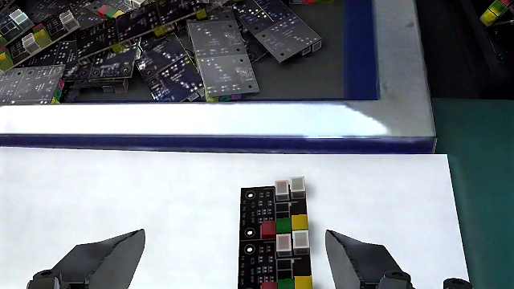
1. Before grasping the circuit board near (299, 38), what lateral and vertical alignment move is needed? Use a full sentence.
For the TCP to aim directly at the circuit board near (299, 38), the required in-plane correction is 0.041 metres right and 0.088 metres up.
2. Before grasping the surface at (507, 171), what lateral and vertical alignment move is needed? Use a full sentence.
For the TCP to aim directly at the surface at (507, 171), the required in-plane correction is 0.157 metres right and 0.004 metres up.
3. Before grasping the surface at (442, 39), what lateral and vertical alignment move is needed? Use a full sentence.
For the TCP to aim directly at the surface at (442, 39), the required in-plane correction is 0.154 metres right and 0.088 metres up.
